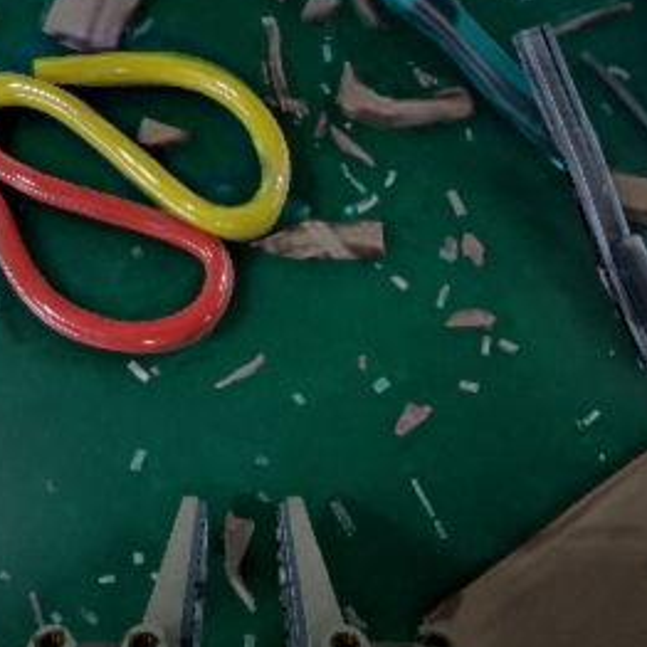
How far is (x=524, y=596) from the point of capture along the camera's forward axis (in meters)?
0.188

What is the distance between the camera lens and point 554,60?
0.729ft

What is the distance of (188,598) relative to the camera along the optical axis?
0.123 m

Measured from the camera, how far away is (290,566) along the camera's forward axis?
0.138 metres

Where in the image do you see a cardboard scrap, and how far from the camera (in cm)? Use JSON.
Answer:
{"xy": [235, 549], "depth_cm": 17.7}
